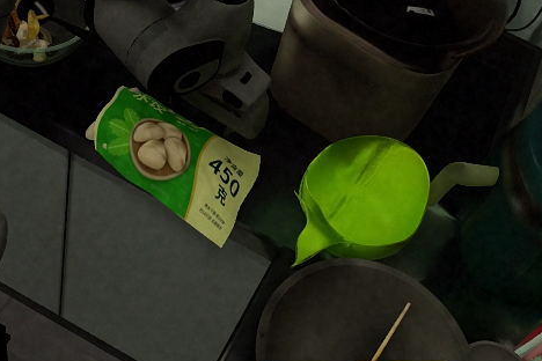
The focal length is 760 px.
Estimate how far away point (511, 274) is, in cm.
107.0
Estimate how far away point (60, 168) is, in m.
1.262
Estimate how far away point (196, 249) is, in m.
1.247
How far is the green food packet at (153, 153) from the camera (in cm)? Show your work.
Real size ≈ 24.6 cm
Edge pixels: (95, 122), (242, 202)
Size in pixels = √((242 - 95)² + (202 - 122)²) = 167 px
Depth = focal length · real size / size in pixels = 760 · 24.6 / 167 = 112.0 cm
